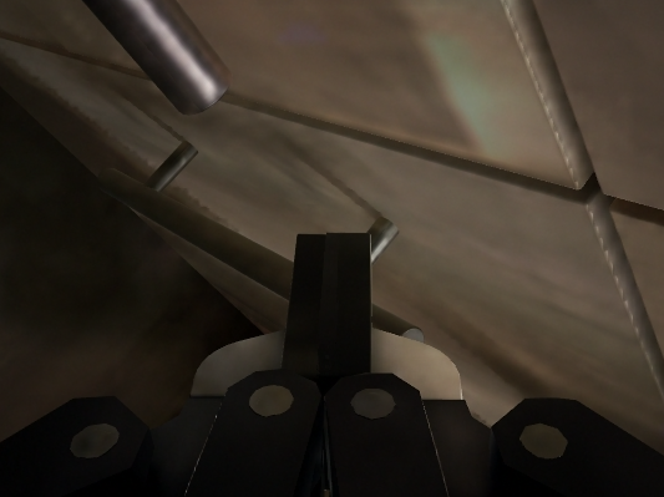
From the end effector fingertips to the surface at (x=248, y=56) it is 9 cm.
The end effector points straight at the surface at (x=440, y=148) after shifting 2 cm right and 1 cm up.
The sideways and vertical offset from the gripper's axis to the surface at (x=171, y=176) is 8 cm left and 7 cm down.
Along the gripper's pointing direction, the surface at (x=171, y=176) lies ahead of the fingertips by 18 cm.
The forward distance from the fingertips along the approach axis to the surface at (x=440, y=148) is 5 cm.
